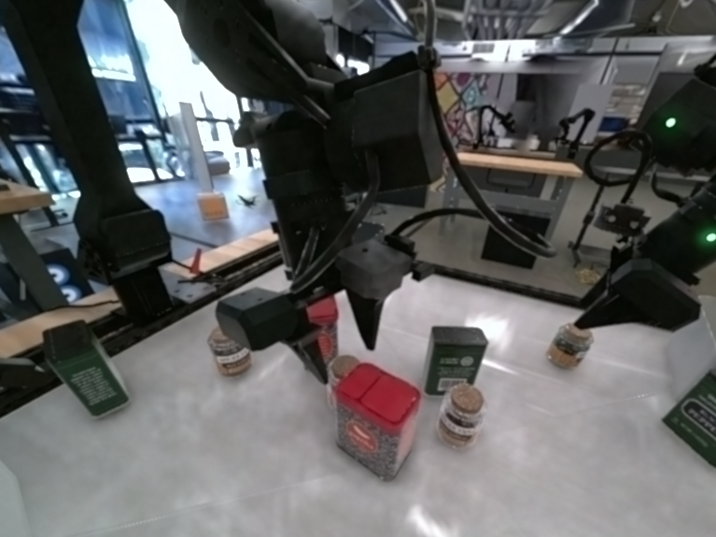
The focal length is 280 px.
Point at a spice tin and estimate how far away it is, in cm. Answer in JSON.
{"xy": [97, 395], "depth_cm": 28.0}
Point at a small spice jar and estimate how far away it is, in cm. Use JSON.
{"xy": [463, 406], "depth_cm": 25.6}
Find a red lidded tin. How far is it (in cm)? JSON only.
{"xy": [385, 443], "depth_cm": 22.5}
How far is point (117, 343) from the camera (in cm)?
36.0
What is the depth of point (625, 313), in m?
0.288
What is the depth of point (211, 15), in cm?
15.4
